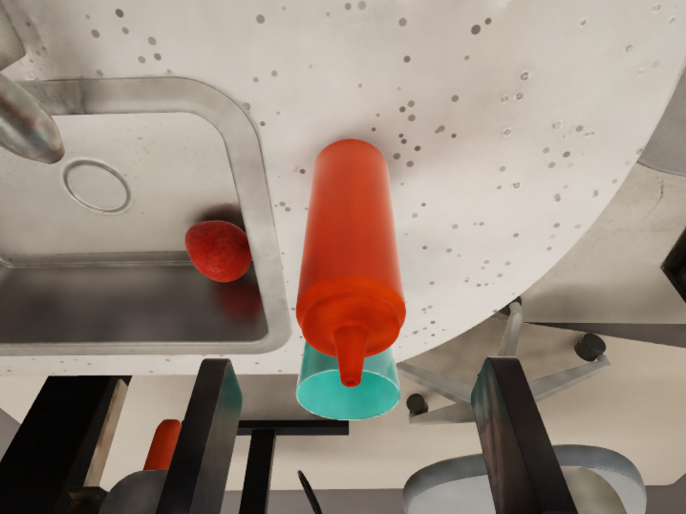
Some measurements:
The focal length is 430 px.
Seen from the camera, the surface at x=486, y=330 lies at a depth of 1189 mm.
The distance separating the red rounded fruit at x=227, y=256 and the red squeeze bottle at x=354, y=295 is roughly 172 mm.
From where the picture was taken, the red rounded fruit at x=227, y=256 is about 273 mm away.
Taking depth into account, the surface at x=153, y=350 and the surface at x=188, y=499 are 229 mm apart.
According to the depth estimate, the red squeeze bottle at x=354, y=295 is 119 mm from the camera.
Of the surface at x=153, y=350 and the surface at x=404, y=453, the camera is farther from the surface at x=404, y=453.
